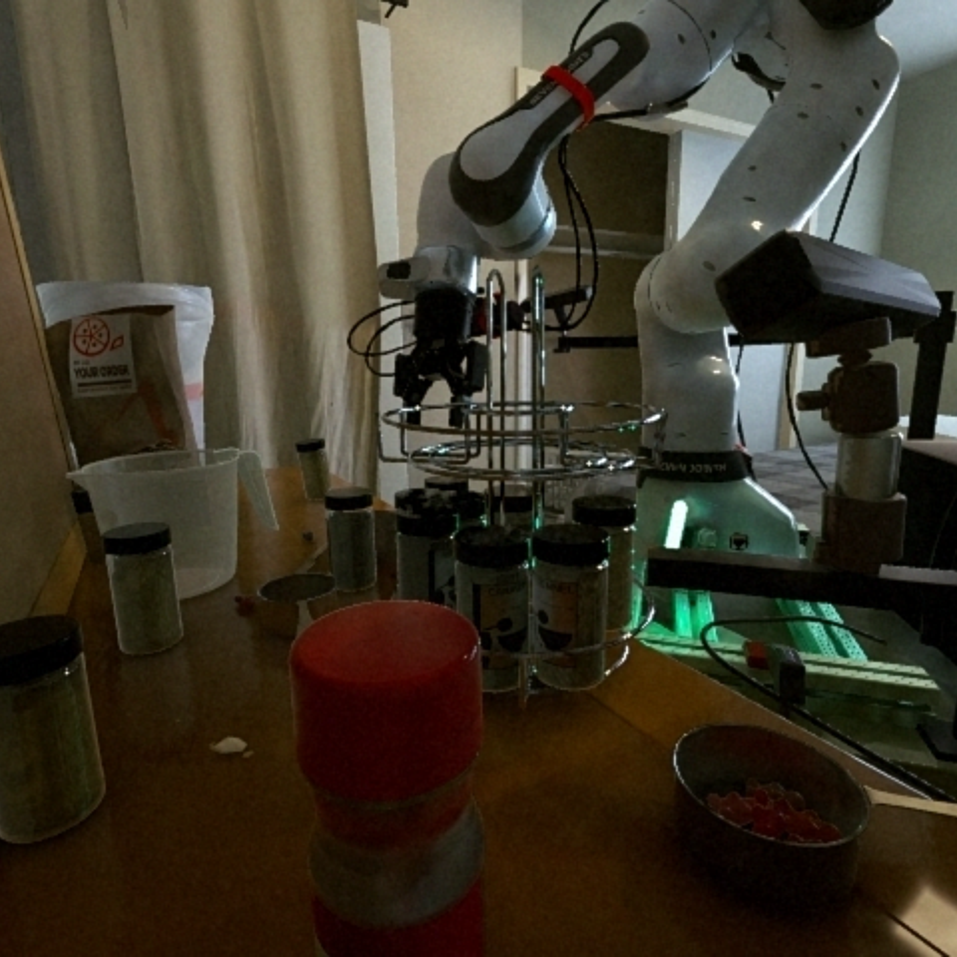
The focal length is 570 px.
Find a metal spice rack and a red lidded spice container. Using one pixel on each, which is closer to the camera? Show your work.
Metal spice rack: at (503, 471), depth ≈ 33.0 cm
Red lidded spice container: at (435, 890), depth ≈ 15.2 cm
Compare the depths: 15.2 < 33.0
Answer: red lidded spice container
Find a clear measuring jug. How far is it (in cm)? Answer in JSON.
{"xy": [206, 503], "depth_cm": 50.8}
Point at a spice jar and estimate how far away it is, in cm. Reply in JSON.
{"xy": [22, 726], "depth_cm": 24.4}
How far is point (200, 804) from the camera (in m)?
0.275
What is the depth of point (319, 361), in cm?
162.7
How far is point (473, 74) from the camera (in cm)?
188.5
